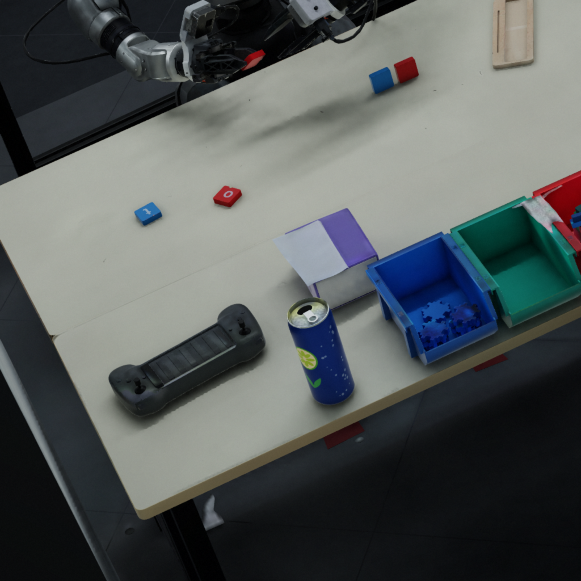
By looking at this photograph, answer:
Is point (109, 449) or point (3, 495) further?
point (109, 449)

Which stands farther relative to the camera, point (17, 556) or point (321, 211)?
point (321, 211)

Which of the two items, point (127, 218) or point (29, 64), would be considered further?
point (29, 64)

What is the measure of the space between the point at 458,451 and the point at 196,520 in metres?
1.049

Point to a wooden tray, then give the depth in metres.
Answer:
[514, 30], 3.376 metres

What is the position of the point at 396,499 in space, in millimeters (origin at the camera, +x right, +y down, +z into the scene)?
(182, 360, 3785)

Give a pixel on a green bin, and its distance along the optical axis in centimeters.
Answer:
(507, 257), 299.1 centimeters

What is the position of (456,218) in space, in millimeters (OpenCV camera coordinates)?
(233, -101, 3082)

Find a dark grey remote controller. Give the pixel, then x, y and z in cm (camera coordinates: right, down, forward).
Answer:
(223,347), at (-9.0, 7.7, 295.3)

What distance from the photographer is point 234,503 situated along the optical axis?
3.875 metres

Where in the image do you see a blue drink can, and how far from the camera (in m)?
(302,321), 2.787 m

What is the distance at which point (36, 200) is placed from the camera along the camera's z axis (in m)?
3.366

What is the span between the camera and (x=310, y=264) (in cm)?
299.0

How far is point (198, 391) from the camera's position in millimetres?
2949

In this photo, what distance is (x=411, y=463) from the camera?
383.9 cm

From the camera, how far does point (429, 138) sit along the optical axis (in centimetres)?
323.5

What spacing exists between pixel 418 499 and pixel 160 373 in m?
0.947

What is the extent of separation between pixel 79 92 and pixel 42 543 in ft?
7.705

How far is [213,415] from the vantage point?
2.908 meters

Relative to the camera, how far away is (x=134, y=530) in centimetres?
388.7

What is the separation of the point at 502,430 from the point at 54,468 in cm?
121.1
